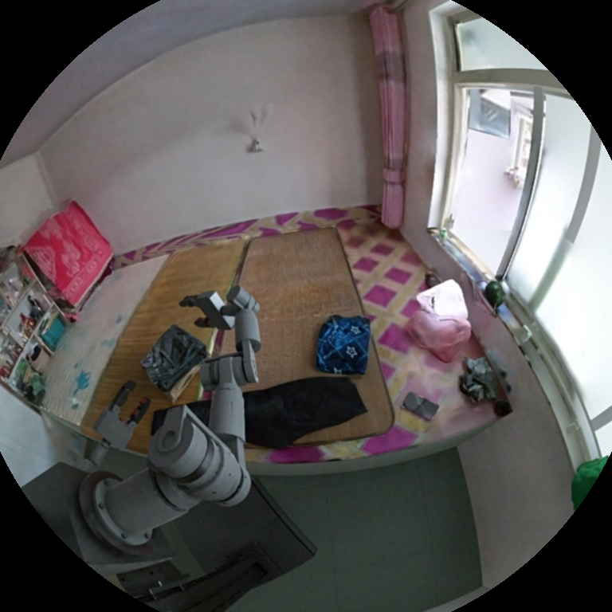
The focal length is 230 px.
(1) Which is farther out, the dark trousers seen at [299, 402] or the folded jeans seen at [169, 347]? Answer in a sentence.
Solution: Between the dark trousers seen at [299, 402] and the folded jeans seen at [169, 347], the object deeper in the scene is the folded jeans.
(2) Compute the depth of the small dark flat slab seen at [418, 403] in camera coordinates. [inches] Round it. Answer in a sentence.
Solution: From the lens, the small dark flat slab seen at [418, 403] is about 32 inches away.
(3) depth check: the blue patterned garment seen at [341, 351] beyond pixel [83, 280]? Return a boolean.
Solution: False
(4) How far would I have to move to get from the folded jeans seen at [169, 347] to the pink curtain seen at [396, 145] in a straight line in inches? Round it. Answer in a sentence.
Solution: The distance separating the folded jeans seen at [169, 347] and the pink curtain seen at [396, 145] is roughly 74 inches.
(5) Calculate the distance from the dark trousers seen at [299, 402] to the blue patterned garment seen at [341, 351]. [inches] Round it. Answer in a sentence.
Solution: Between the dark trousers seen at [299, 402] and the blue patterned garment seen at [341, 351], the distance is 12 inches.
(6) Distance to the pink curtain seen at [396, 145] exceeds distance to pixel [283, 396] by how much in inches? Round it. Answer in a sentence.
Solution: Taking pixel [283, 396] as the reference, the pink curtain seen at [396, 145] is farther away by 13 inches.
